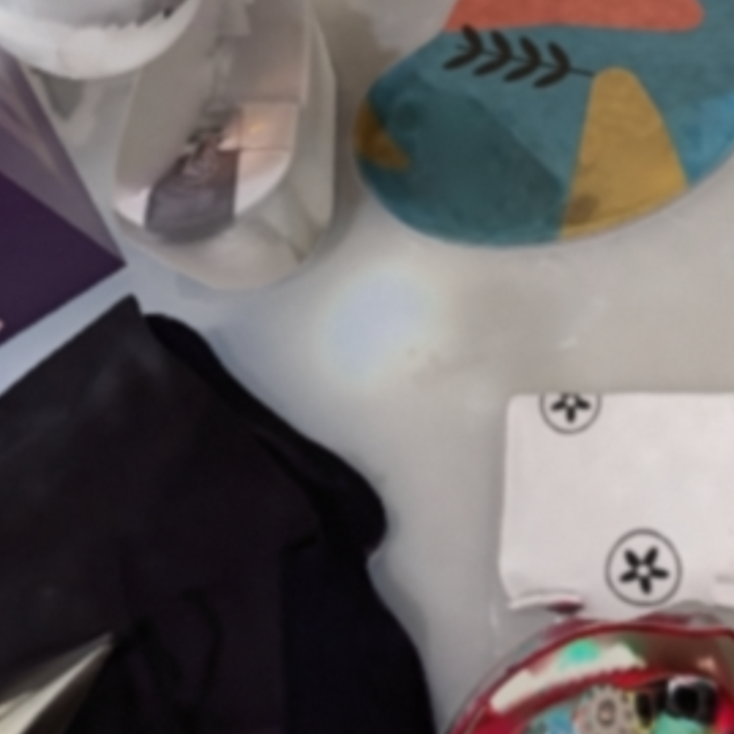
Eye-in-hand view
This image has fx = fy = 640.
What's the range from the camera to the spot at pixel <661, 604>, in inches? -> Roughly 8.8 in.
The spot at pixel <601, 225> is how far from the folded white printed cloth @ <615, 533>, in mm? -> Roughly 153 mm.
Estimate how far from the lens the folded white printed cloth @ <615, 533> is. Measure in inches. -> Roughly 9.7 in.
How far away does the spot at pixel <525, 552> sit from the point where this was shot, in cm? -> Roughly 25.2 cm.
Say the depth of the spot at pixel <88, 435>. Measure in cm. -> Roughly 27.4 cm.
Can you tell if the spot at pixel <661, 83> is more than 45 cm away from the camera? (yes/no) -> No.
